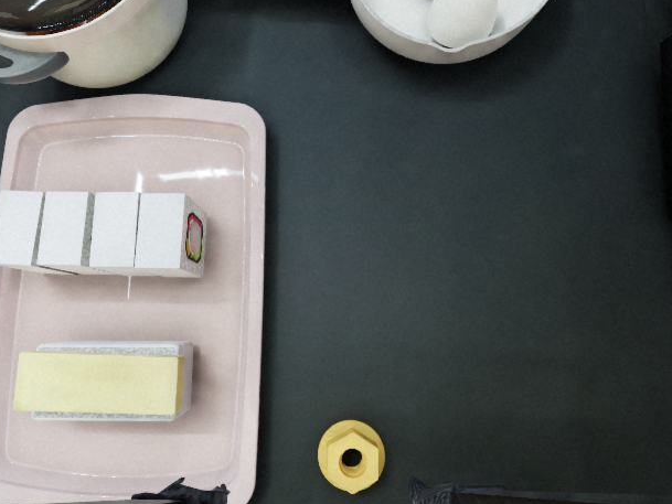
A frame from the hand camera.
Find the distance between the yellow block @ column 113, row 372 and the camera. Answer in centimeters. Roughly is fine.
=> 17 centimeters
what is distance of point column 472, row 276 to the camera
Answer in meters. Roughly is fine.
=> 0.22 meters
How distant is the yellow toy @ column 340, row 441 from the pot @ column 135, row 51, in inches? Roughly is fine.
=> 9 inches
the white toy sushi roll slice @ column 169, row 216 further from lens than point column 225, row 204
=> No
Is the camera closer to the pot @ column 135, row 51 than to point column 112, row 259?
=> No
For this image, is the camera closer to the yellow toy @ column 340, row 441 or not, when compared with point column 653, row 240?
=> Yes
